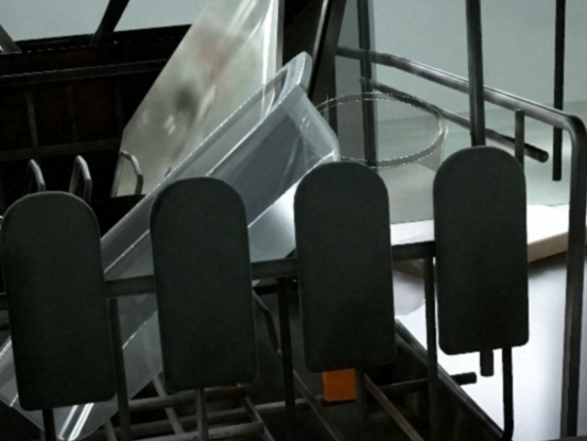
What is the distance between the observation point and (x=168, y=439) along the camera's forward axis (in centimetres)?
42.3

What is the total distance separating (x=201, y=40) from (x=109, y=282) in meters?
0.35

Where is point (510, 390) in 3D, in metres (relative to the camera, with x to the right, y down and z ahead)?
(0.068, 0.053, 0.413)

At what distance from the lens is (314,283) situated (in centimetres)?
37.5

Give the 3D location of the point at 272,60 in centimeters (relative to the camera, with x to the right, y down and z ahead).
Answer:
(-1.0, -7.3, 59.5)

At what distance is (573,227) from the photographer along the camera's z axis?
409 mm

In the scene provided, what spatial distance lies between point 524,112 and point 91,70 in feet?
1.18

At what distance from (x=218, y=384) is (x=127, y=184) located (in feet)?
1.15

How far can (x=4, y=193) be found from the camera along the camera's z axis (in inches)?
29.74

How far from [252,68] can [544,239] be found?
0.29m

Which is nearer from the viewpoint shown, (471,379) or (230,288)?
(230,288)

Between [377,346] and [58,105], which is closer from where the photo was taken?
[377,346]

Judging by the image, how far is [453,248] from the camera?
0.38m

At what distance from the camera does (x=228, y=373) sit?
1.237ft

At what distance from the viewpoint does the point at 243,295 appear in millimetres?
372

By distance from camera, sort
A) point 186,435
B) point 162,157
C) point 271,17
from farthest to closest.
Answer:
point 162,157 > point 271,17 > point 186,435

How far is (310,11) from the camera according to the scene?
0.64 metres
